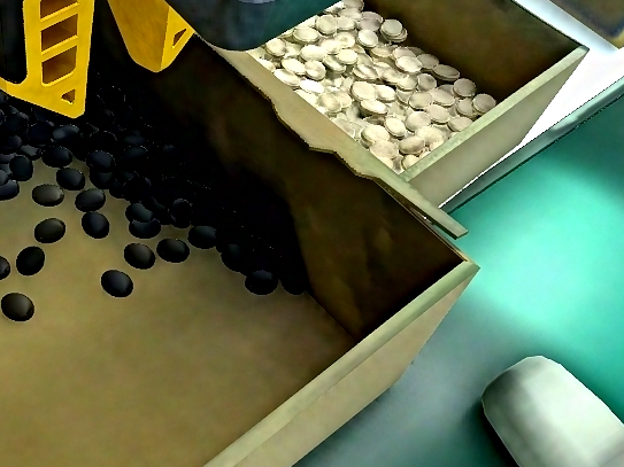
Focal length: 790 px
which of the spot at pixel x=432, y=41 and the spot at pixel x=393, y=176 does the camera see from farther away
the spot at pixel x=432, y=41

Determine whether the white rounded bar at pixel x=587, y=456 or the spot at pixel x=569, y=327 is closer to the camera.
the white rounded bar at pixel x=587, y=456

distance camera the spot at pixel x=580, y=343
approximately 341 millimetres

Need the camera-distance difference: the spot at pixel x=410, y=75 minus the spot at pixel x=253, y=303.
approximately 81 millimetres

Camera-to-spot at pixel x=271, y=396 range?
approximately 282 millimetres

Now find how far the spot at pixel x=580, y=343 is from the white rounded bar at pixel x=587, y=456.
approximately 70 millimetres

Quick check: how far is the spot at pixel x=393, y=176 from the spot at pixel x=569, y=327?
approximately 126 millimetres

